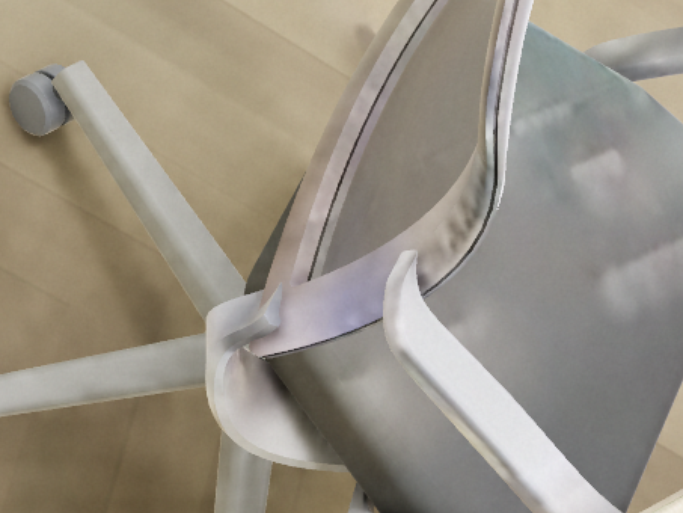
Operator: camera to the surface at <104, 88> distance pls
Give it in m. Roughly is fine.
Robot: I'd say 2.8 m.
Operator: Estimate the true distance between the surface at <107, 415> and the office chair at <519, 224>. Give it in m. Roughly is fine.
Robot: Somewhere around 0.5 m.
Operator: i need the depth for the office chair at <519, 224>
Give it in m. Roughly is fine.
Robot: That's 2.4 m.
Operator: Determine the distance from the surface at <650, 332> to the surface at <127, 163>. Give it in m. Roughly is fine.
Robot: Best guess: 0.5 m.
Operator: Less than 3.8 m from the camera: is that where the surface at <127, 163> is? (Y/N)
Robot: Y.
Operator: Depth-wise, which is further back, the surface at <679, 350> or the surface at <336, 9>?
Robot: The more distant is the surface at <336, 9>.
Operator: What's the distance to the surface at <107, 415> from the camera position in m? Roughly is fine.
Robot: About 2.7 m from the camera.
Operator: Find the depth of the surface at <44, 350>. Give it in m. Roughly is fine.
Robot: Depth: 2.7 m.
